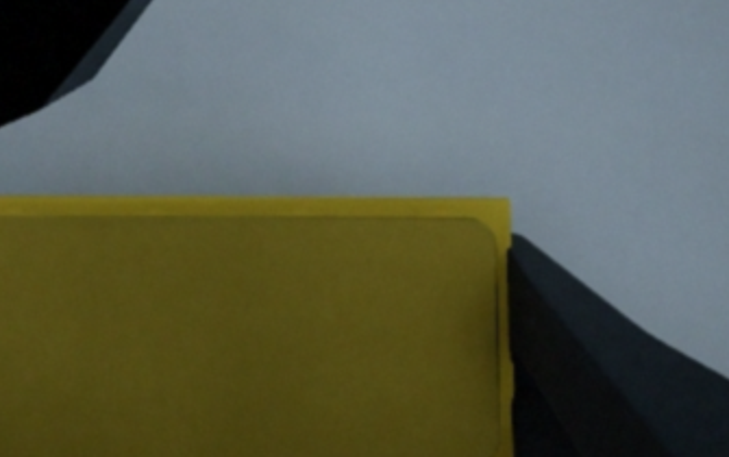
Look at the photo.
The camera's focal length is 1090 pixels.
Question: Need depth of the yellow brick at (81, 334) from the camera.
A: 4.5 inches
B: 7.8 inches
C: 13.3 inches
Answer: A

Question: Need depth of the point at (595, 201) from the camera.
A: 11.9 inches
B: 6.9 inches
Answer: B

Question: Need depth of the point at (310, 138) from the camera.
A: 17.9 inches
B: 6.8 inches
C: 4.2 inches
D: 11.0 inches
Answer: B

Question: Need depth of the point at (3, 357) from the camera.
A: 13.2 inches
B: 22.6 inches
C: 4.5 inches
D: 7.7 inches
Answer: C

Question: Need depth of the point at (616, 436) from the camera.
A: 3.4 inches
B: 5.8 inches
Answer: A

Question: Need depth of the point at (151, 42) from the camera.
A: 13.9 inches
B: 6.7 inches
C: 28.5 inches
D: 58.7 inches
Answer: B

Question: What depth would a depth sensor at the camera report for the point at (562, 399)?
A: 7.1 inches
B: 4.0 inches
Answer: B

